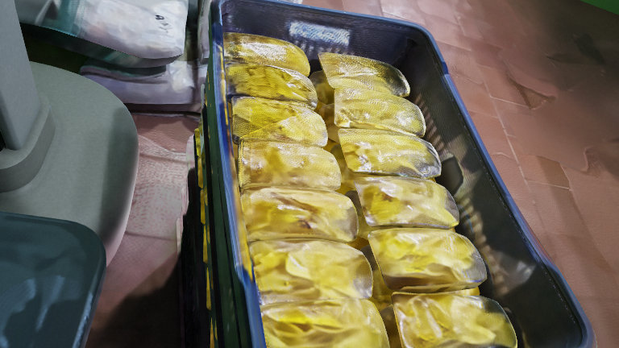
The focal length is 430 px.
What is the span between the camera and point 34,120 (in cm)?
80.0

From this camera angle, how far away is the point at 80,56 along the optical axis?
4.149 feet

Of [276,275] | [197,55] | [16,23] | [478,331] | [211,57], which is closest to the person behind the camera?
[276,275]

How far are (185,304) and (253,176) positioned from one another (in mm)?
552

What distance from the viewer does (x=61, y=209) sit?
79.8 cm

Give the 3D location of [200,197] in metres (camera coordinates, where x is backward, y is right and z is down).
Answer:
(-0.817, -0.208, 0.045)

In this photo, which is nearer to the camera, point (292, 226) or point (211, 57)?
point (292, 226)

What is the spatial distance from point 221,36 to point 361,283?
389mm

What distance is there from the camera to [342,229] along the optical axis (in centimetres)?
54.7

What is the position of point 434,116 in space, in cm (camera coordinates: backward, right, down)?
(-76.4, 22.2, -10.3)

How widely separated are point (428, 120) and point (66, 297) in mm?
627

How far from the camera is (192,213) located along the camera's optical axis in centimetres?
79.5

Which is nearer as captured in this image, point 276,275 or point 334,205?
point 276,275

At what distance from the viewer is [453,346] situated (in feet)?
1.60

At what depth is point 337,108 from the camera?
2.309 feet

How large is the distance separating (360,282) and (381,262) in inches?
2.01

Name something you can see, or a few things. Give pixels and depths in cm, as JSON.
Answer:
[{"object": "sealed pack", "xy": [402, 115], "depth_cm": 73.0}]

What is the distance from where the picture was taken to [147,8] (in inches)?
46.04
